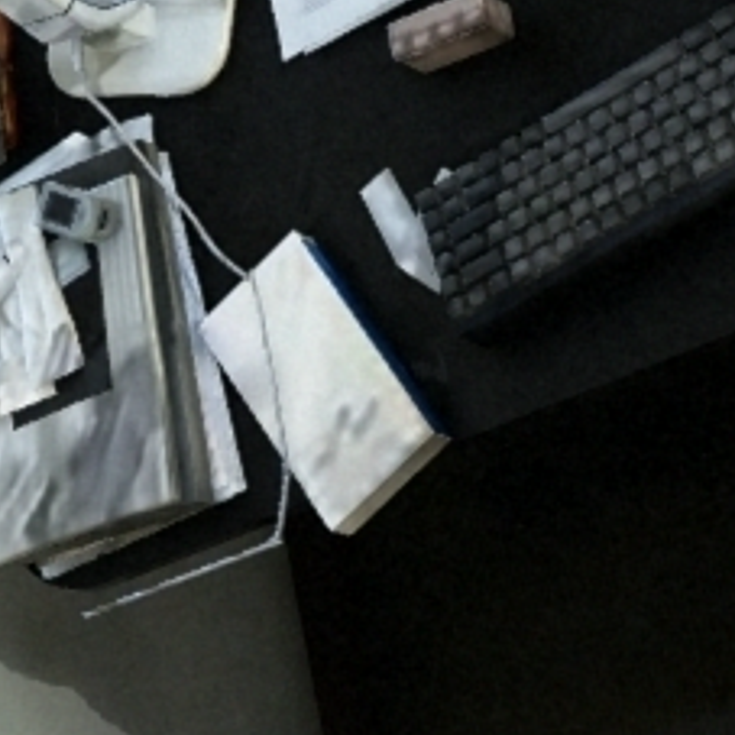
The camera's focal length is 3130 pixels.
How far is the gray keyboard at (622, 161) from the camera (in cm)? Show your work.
True size ~ 12.5 cm
Edge pixels: (583, 94), (670, 245)
Apparent size = sqrt((670 - 583)**2 + (245 - 94)**2) = 174 px
Depth = focal length * true size / apparent size = 3130 * 12.5 / 174 = 224.9 cm
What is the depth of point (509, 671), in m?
3.009
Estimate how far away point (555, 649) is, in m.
2.986
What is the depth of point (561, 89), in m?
2.238
